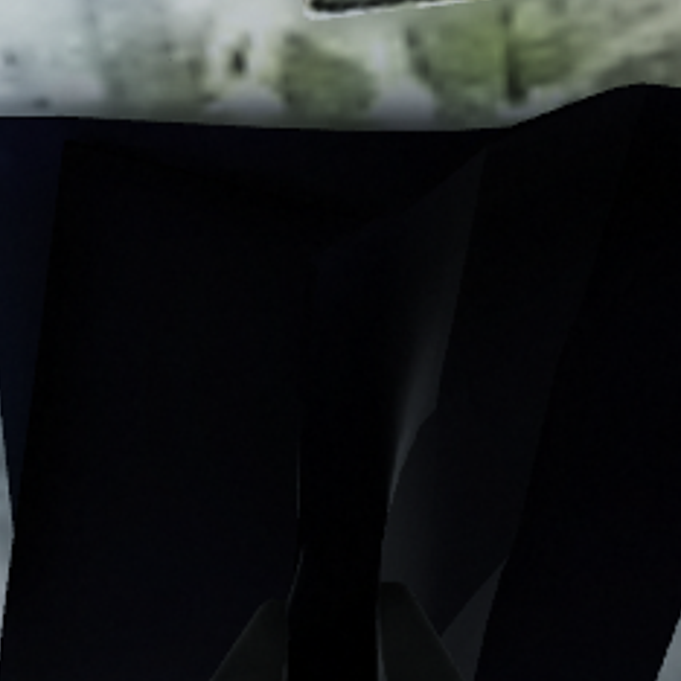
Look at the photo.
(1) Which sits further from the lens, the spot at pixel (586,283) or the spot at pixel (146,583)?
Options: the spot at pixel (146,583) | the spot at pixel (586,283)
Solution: the spot at pixel (146,583)
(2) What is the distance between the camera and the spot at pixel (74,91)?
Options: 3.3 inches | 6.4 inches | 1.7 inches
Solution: 6.4 inches
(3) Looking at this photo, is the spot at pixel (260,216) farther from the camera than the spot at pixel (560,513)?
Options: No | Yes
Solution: No
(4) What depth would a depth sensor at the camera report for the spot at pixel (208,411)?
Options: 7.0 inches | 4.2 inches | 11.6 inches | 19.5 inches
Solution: 7.0 inches
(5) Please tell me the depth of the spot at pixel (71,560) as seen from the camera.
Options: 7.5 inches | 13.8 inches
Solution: 7.5 inches
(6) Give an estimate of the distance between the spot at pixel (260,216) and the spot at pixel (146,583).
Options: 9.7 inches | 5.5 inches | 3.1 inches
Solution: 3.1 inches
